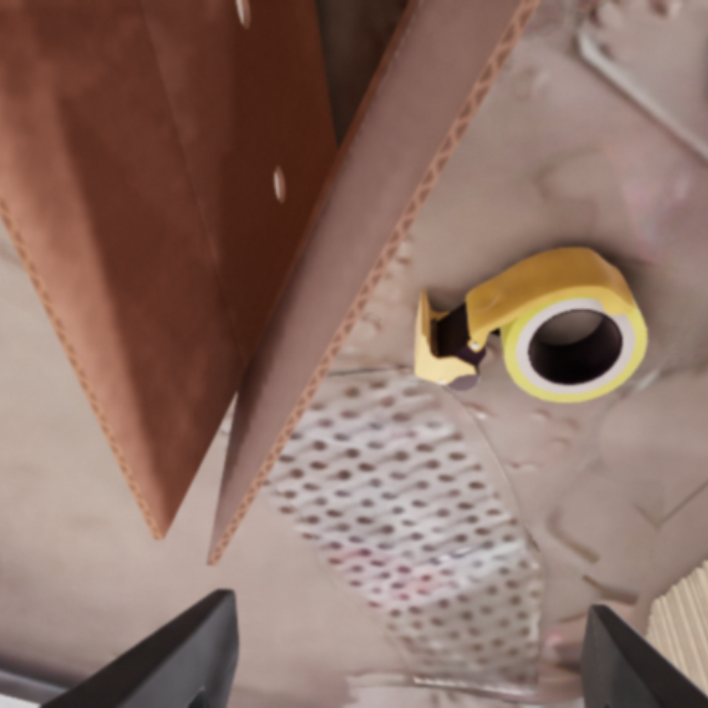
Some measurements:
### Looking at this wrist-camera photo, should the end effector go up or down to be pointed right at the surface at (427, 19)?
up

### how much up/down does the arm need to go, in the gripper's own frame, to face the surface at (283, 27) straight on
Measure in metres.
0.117 up

### How far would the fingers have to move in a straight line to touch the yellow tape dispenser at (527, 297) (metres)?
0.368

### With 0.55 m more along my pointing direction, would I still be short of the surface at (283, 27)?
no

### How far is it from the fingertips to the surface at (37, 43) (metres)?
0.140

